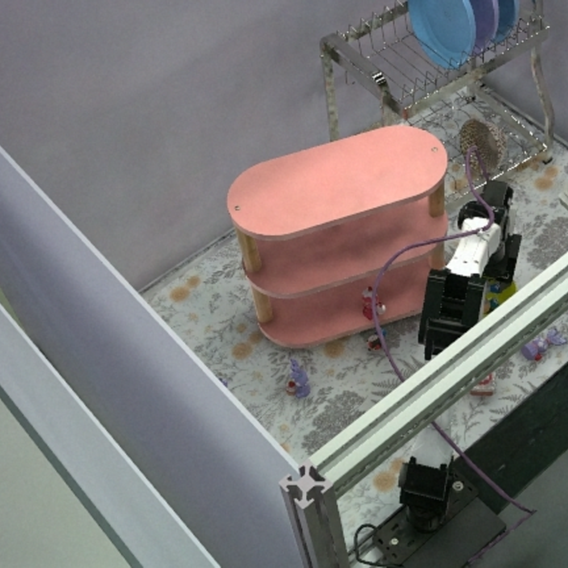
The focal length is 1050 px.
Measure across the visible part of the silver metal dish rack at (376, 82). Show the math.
True size ~ 47.0 cm
Opposite edges: (324, 90), (547, 90)
Apparent size = 547 - 324 = 223 px
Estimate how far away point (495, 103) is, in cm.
236.7
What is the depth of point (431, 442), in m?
1.702
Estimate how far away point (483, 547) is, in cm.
179.2
